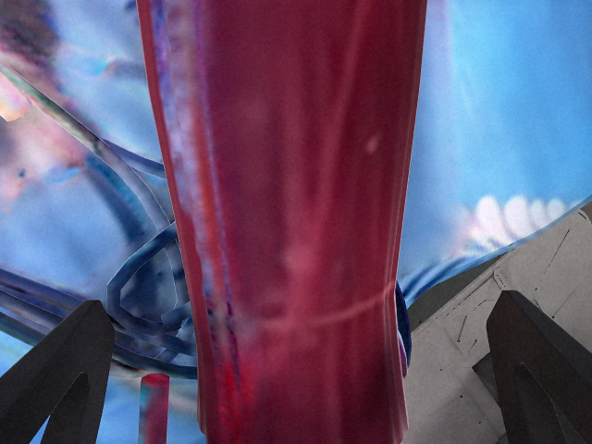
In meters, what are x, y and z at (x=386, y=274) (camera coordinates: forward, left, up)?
(0.108, -0.022, -0.013)

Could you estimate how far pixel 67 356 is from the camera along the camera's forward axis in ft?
0.285

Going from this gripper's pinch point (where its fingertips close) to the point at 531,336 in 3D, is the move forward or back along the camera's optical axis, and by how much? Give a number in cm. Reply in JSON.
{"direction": "back", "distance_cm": 1.8}

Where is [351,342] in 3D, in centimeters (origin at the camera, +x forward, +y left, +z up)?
(10.0, -1.2, -2.7)

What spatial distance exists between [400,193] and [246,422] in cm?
6.4

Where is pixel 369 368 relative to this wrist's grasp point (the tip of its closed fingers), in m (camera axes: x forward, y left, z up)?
(-0.001, -0.016, -0.013)

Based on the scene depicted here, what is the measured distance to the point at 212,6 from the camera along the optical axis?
8.6cm

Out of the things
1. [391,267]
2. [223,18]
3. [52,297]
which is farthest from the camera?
[52,297]

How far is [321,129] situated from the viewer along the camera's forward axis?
0.090m

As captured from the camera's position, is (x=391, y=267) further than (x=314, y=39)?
Yes

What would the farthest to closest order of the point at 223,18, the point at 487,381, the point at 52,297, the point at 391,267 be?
the point at 487,381 → the point at 52,297 → the point at 391,267 → the point at 223,18

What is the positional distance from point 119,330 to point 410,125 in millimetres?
104

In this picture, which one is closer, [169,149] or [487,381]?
[169,149]

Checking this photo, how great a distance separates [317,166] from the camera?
0.299 feet

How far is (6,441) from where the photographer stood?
2.75 inches

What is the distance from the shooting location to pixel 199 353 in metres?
0.112

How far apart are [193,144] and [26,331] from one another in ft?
0.276

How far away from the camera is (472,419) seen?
77.2 centimetres

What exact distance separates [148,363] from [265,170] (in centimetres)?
8.6

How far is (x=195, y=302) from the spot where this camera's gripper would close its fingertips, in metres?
0.024

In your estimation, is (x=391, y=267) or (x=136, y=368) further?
(x=136, y=368)

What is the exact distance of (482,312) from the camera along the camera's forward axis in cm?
74.3

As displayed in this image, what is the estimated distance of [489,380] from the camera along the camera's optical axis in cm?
72.3

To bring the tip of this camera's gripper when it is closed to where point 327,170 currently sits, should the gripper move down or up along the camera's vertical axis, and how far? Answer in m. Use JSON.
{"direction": "up", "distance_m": 0.031}

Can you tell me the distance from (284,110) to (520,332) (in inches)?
2.56

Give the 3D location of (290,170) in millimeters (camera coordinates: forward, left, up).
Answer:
(91, 1, 10)

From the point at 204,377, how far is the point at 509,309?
71mm
